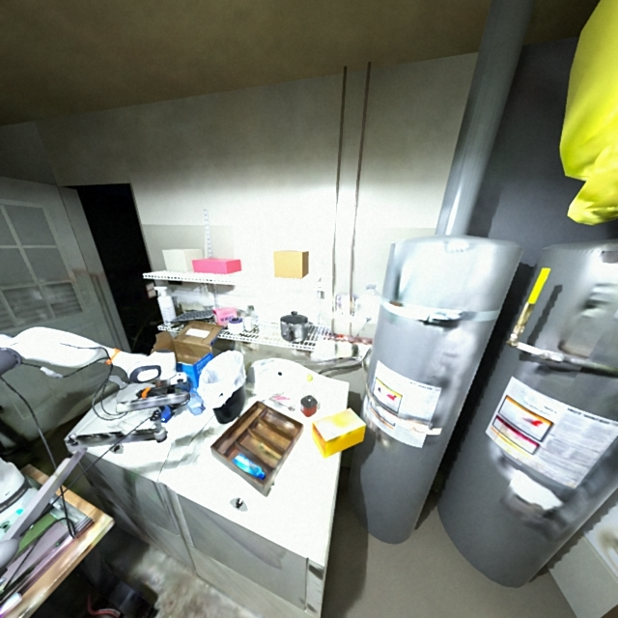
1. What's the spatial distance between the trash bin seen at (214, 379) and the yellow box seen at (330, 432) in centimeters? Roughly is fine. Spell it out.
Sixty-seven centimetres
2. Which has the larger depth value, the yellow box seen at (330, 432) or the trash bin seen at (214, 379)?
The trash bin
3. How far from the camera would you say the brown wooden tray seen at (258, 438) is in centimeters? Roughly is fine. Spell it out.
Eighty-seven centimetres
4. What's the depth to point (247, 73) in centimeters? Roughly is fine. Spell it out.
Ninety-five centimetres
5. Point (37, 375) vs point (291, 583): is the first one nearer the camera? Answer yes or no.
No
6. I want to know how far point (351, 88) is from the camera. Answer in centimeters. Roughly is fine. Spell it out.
Ninety-four centimetres
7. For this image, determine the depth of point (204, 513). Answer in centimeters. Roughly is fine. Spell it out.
Seventy-six centimetres
